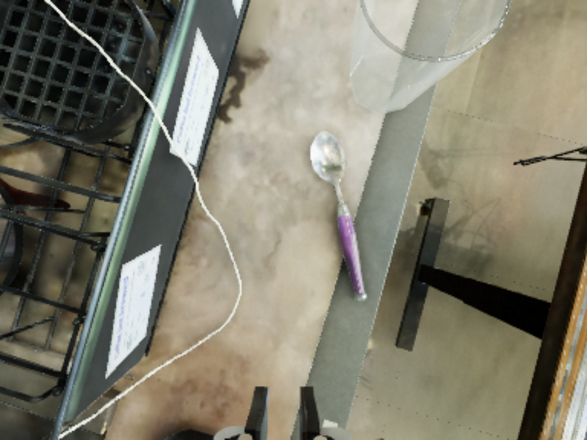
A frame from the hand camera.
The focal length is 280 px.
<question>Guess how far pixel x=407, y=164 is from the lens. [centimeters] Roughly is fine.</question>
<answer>roughly 29 cm</answer>
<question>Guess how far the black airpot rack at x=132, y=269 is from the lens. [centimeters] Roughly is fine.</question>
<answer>roughly 21 cm</answer>
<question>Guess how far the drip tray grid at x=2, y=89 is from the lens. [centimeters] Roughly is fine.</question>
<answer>roughly 19 cm</answer>
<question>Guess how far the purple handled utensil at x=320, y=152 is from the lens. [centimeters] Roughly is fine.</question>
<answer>roughly 28 cm</answer>
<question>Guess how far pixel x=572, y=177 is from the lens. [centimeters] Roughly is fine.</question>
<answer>roughly 113 cm</answer>
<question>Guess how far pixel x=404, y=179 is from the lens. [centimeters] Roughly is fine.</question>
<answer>roughly 29 cm</answer>
